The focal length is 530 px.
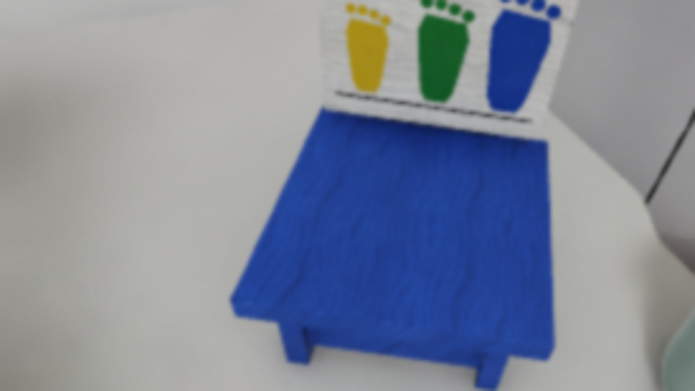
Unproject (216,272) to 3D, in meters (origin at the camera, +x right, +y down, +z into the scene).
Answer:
(-0.069, 0.048, 0.350)

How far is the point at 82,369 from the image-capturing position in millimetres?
313

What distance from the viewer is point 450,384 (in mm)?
285

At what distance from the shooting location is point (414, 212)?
28.8 cm

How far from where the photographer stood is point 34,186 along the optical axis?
0.410 meters

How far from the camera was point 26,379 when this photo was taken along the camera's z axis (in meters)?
0.312

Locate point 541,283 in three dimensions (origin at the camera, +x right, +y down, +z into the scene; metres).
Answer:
(0.103, 0.045, 0.249)

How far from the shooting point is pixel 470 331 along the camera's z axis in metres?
0.235

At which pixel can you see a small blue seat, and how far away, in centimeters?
(379,189), 30.1 centimeters

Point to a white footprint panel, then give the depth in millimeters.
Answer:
[412, 13], 268 millimeters

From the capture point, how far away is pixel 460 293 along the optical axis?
0.819 feet

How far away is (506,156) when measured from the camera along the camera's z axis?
31.5 cm

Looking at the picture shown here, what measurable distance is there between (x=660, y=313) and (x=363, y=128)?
226 millimetres

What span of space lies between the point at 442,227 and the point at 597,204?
0.167 meters
